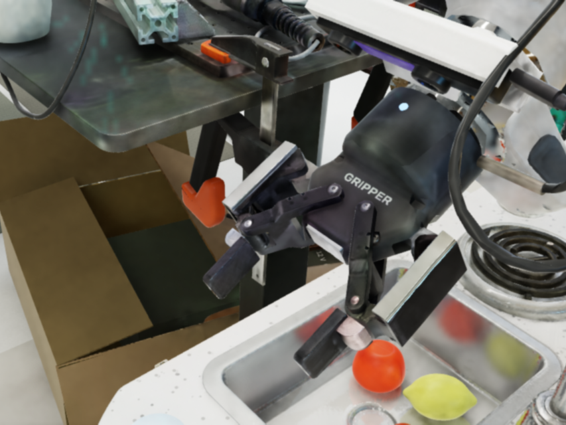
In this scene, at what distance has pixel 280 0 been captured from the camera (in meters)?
0.75

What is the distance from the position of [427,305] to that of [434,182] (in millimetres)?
69

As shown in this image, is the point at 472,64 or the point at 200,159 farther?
the point at 200,159

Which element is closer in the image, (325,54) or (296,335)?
(296,335)

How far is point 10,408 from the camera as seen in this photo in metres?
1.24

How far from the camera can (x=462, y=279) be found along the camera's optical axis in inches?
27.23

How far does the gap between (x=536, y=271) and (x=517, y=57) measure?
10.2 cm

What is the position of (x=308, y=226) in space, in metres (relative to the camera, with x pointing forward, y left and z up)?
(0.442, -0.015, -0.008)

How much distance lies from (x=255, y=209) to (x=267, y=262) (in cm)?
46.6

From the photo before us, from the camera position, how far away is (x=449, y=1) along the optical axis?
469mm

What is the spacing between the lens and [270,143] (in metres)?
0.69

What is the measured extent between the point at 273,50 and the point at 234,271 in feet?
0.84

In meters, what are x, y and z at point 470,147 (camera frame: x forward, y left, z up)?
(0.428, -0.106, 0.037)

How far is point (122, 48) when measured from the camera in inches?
29.02

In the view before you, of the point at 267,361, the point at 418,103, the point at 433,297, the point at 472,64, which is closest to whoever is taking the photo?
the point at 472,64

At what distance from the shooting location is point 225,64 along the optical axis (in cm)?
69.3

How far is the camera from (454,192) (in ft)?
1.05
